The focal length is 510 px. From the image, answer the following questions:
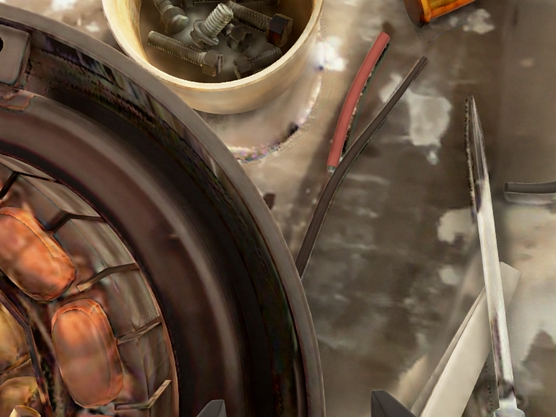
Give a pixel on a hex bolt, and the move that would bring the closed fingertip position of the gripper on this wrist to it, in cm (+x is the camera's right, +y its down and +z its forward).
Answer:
(281,35), offset (-0.4, -9.7, 4.3)

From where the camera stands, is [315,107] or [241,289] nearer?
[241,289]

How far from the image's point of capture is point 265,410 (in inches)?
5.06

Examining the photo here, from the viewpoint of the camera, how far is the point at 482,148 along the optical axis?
0.157 meters

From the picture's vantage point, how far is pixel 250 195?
0.377 feet

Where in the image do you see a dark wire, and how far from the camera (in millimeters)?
[308,247], 159 millimeters

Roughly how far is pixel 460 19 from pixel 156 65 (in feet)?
0.324

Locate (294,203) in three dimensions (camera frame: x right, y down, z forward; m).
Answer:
(0.005, -0.002, 0.164)

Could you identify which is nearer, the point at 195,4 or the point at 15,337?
the point at 15,337

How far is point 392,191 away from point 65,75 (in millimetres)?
100

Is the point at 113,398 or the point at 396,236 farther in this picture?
the point at 396,236

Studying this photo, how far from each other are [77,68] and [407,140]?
99mm

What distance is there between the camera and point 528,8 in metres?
0.166

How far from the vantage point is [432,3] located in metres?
0.156

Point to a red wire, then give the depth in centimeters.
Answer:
(382, 38), 16.2 centimeters

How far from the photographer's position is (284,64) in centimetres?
13.4

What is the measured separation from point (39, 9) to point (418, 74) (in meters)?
0.126

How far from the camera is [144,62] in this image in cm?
13.5

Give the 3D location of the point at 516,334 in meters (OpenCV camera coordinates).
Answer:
(0.075, 0.039, 0.161)

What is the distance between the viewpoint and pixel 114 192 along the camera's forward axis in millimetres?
125
